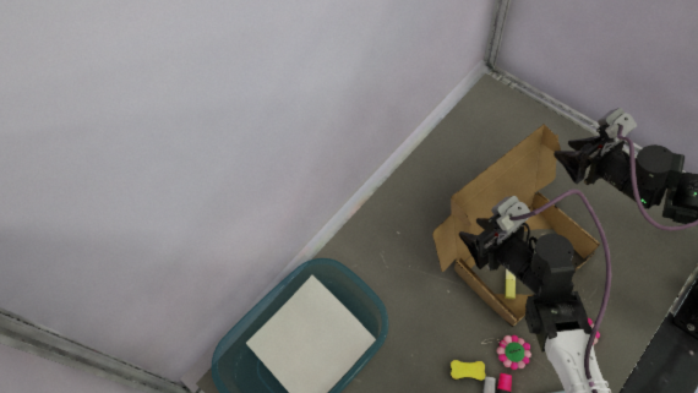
A string stretched from the white square sheet at <303, 336> to the pink flower ornament at <508, 355> would measure eighteen inches.
Relative to the camera, the yellow bone-shaped eraser at <470, 367> sits at a depth of forty-five inches.
Measured point to point, the yellow bone-shaped eraser at <470, 367> and the surface at <183, 192> are twenty-eight inches apart.
Along the camera's viewing axis, the pink flower ornament at <508, 355> is forty-five inches out.
The surface at <147, 202> sits thirty-one inches from the camera.
distance from the surface at <517, 266> to the surface at <440, 383> is roughly fifteen inches
Looking at the surface at <183, 192> and the surface at <440, 383>, the camera sits closer to the surface at <183, 192>.
The picture puts the white square sheet at <303, 336> at a depth of forty-seven inches.
